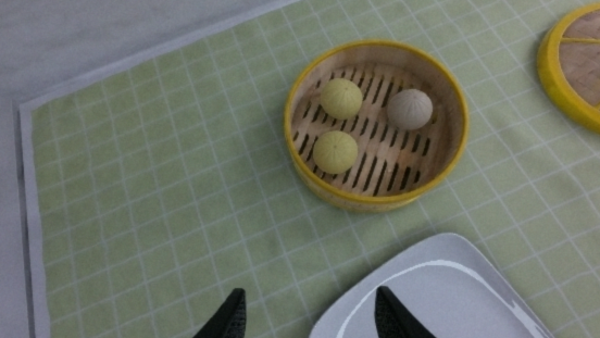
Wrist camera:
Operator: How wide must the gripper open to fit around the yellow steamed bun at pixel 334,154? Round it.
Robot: 5cm
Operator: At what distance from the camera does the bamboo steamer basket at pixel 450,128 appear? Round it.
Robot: 33cm
